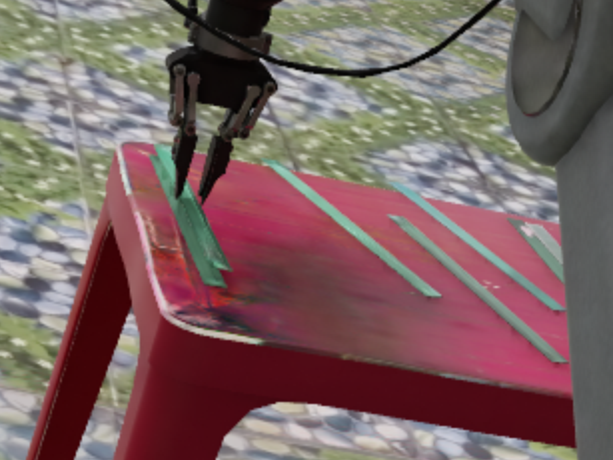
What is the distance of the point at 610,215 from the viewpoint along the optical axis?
3.718 ft

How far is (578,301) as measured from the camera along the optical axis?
1150 millimetres

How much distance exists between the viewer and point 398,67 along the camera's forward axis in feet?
4.43

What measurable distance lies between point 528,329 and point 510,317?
0.02 m

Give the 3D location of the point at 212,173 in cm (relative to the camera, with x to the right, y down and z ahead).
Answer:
(-7.8, -4.7, 167.2)

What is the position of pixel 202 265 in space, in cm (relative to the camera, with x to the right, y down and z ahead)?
(-8.2, 2.8, 158.6)

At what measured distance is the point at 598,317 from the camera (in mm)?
1120

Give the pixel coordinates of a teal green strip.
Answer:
(480, 249)

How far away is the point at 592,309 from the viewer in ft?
3.71

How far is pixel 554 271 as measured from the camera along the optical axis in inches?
71.22

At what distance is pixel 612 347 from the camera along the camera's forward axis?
1.10 meters

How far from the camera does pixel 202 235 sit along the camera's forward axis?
1.61 meters
